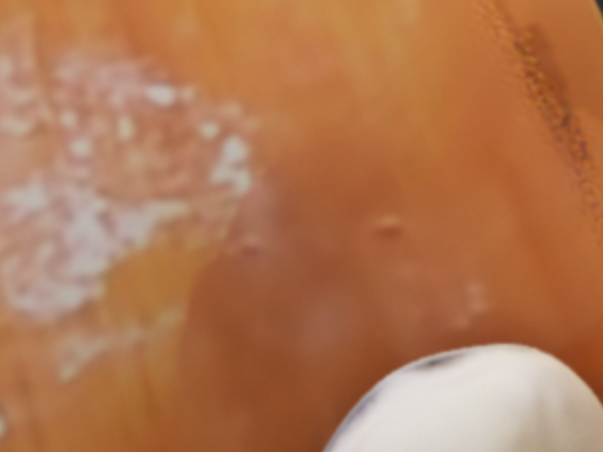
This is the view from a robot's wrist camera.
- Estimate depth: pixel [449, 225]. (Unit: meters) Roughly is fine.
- 0.23 m from the camera.
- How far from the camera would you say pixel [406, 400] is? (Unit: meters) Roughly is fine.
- It's roughly 0.20 m from the lens.
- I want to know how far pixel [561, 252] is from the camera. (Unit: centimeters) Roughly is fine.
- I'd estimate 23 cm.
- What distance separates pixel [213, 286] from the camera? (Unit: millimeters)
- Depth: 233 mm.
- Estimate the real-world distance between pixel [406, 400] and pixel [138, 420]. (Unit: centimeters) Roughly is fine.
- My estimate is 6 cm.
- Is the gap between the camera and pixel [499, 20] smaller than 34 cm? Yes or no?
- Yes
